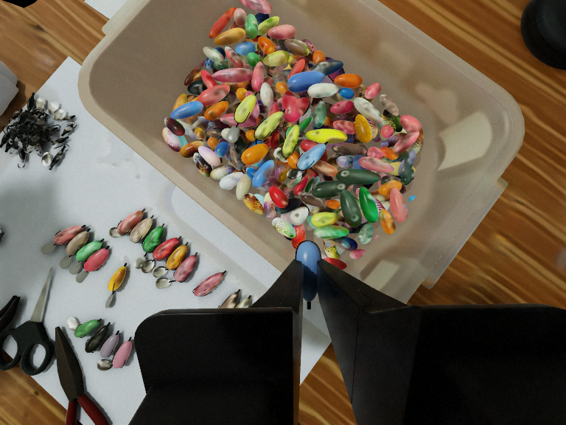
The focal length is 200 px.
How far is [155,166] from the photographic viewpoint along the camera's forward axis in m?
0.149

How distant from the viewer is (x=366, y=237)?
197 mm

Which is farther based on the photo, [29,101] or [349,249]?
[29,101]

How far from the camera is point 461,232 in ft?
0.469

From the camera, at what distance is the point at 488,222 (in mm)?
230

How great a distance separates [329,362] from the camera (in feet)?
0.734

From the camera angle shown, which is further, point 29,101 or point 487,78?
point 29,101

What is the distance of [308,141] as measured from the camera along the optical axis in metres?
0.193

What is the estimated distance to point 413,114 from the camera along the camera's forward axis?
20.4 cm

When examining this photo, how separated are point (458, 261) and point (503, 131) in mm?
145

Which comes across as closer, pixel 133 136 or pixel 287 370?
pixel 287 370

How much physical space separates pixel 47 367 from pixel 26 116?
29.6 centimetres

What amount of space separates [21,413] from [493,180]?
1.737 feet

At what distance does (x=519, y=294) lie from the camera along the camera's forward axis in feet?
0.736

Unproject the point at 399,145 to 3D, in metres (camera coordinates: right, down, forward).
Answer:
(0.111, -0.064, 0.188)

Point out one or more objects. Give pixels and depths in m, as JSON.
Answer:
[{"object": "red handled needle nose pliers", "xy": [73, 392], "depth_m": 0.217}]

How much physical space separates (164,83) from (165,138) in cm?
5.4

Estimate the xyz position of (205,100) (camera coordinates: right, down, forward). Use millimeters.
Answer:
(-78, -112, 198)
